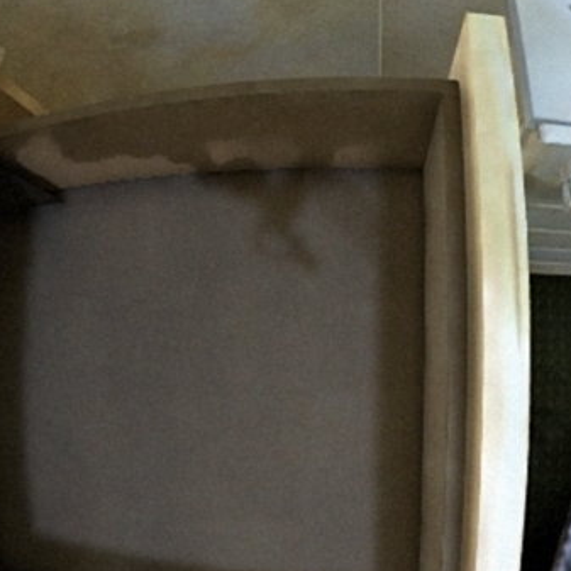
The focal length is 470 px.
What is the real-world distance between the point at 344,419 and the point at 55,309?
21.8cm

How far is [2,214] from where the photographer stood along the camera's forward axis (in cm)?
34.2

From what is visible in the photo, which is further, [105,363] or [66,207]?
[66,207]

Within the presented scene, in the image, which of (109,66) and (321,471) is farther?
(109,66)

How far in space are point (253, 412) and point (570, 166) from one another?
0.242m

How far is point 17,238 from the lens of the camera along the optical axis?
1.098 feet

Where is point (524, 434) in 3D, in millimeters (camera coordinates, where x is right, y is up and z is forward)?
(84, -53, 147)

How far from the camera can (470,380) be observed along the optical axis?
0.576ft

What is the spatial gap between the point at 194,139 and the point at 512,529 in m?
0.249

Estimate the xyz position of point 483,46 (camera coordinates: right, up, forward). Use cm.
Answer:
(8.0, 10.6, 17.5)

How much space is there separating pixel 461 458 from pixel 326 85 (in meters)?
0.173

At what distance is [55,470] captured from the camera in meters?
0.301

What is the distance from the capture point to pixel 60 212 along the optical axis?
0.329 metres

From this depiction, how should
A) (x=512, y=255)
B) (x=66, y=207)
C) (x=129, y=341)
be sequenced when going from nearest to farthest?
(x=512, y=255), (x=129, y=341), (x=66, y=207)

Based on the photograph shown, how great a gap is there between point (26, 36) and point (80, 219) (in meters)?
0.191

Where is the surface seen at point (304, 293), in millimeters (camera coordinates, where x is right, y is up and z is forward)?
(11, -5, 284)

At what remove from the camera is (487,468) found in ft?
0.486

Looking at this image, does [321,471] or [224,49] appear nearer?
[321,471]

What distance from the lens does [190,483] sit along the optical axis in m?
0.280

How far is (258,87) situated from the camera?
21.1cm

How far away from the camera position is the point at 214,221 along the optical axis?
0.302m

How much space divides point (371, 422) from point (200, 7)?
0.326 metres

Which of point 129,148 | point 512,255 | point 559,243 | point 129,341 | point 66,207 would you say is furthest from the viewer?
point 559,243
